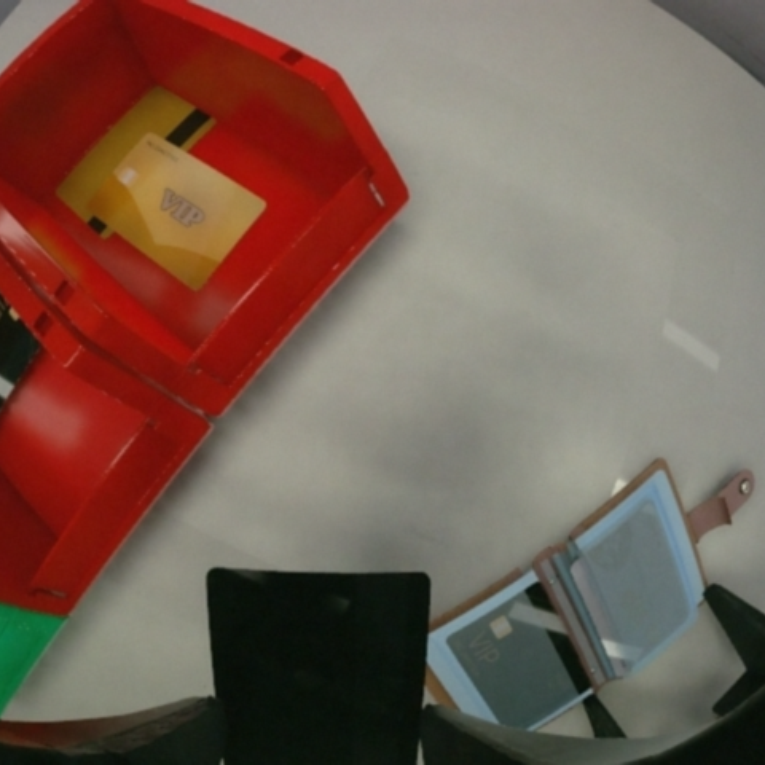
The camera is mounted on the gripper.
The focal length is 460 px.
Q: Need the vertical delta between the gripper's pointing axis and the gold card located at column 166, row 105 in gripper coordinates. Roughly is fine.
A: 21 cm up.
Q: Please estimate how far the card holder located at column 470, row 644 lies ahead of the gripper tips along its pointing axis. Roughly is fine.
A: 8 cm.
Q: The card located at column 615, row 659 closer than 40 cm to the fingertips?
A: Yes.
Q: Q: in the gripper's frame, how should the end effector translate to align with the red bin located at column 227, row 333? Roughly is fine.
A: 3 cm left, then 8 cm up.
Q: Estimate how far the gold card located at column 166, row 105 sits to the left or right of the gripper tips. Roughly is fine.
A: 9 cm left.
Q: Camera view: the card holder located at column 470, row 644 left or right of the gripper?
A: Right.
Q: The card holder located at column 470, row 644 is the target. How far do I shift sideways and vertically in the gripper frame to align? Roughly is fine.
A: 7 cm right, then 6 cm down.
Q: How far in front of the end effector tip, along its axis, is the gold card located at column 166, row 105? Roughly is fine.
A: 16 cm.
